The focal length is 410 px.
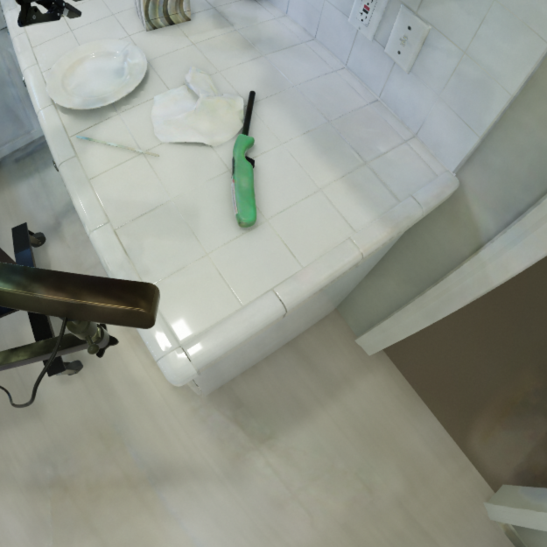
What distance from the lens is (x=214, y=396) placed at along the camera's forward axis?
1418 mm

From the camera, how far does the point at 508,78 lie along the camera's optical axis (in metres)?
0.505

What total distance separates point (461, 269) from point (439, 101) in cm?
37.2

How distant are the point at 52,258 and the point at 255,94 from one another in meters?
1.212

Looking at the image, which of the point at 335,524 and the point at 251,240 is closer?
the point at 251,240

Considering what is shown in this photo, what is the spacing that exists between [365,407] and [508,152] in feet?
3.682

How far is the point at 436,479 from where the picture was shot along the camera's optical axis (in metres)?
1.382

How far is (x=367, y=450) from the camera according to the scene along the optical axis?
1405 millimetres

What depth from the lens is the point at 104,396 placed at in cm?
136.0

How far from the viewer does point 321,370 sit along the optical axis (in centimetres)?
149.7

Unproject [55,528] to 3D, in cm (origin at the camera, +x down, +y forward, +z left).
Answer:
(95.5, 115.2, 78.1)

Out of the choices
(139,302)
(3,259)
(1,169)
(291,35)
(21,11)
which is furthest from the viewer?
(1,169)

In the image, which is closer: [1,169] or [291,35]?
[291,35]

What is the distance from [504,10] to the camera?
0.436 meters

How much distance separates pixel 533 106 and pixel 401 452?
1.309 m

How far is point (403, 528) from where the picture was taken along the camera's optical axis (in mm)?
1303

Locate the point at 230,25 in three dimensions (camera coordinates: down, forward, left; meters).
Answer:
(-0.563, 0.810, 0.102)
